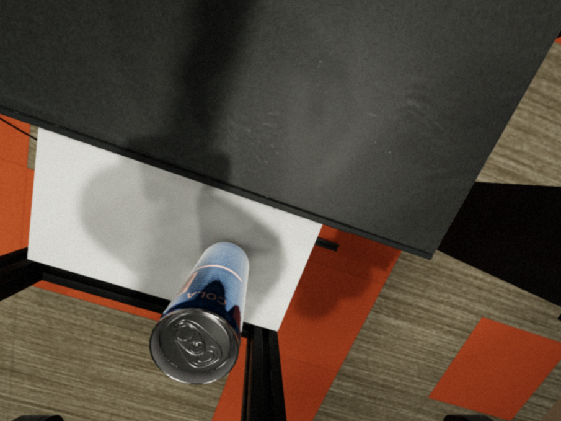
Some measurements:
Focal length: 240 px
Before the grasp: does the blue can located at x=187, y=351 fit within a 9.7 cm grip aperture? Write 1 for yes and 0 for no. 1
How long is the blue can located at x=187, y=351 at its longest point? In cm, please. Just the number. 11.5
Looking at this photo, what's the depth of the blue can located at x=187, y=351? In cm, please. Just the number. 14.1
